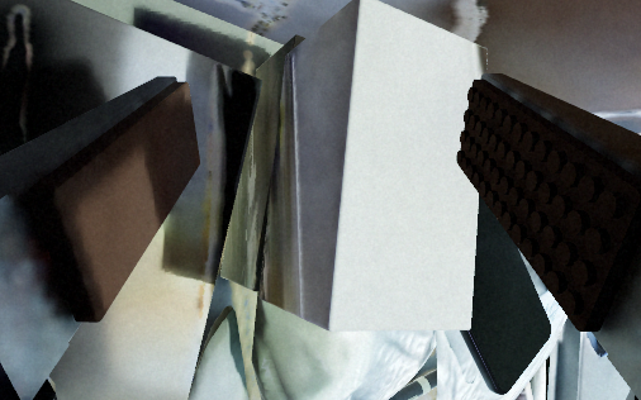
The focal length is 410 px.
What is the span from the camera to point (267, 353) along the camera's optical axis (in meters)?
0.206

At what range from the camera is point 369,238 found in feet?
0.478

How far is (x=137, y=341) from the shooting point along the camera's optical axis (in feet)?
0.579

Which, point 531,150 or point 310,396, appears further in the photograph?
point 310,396

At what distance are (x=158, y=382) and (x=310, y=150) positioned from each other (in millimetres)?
124

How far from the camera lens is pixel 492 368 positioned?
254 mm

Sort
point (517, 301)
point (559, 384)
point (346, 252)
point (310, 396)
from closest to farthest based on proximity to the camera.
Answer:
point (346, 252) < point (310, 396) < point (517, 301) < point (559, 384)

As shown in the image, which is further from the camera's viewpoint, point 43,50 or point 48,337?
point 43,50

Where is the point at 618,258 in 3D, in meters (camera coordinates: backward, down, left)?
(-0.048, 0.007, -0.033)

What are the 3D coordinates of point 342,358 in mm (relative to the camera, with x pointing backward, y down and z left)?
(-207, 80, -11)

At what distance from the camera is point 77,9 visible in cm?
17.0

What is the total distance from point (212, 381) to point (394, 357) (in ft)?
0.339

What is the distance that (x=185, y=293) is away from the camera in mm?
188

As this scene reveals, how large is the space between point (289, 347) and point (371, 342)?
0.146ft

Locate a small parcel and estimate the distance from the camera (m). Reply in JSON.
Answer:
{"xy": [361, 182], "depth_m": 0.145}

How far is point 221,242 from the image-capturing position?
0.197 m

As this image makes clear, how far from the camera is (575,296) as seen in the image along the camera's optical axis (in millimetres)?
53
